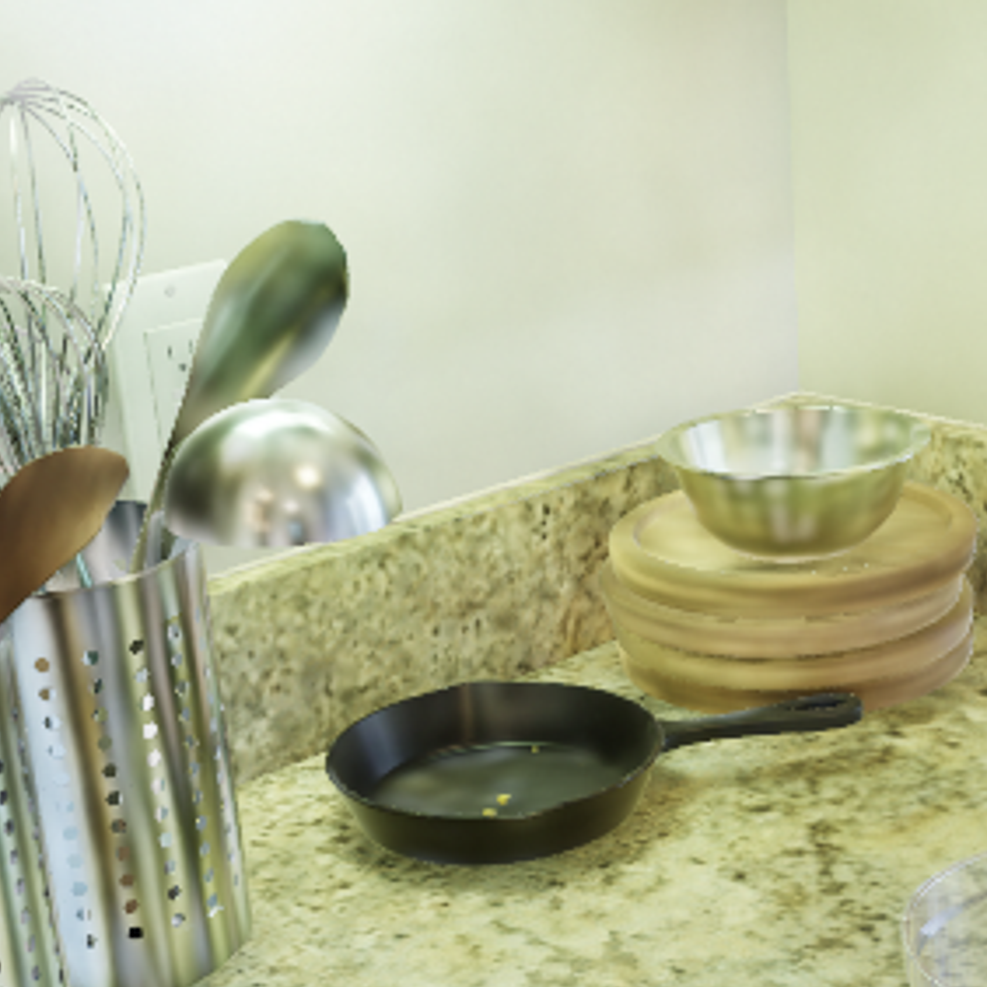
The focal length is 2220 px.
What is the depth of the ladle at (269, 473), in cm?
80.0
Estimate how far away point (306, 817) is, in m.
1.06
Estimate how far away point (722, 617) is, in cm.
109.8
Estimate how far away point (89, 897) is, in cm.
87.2
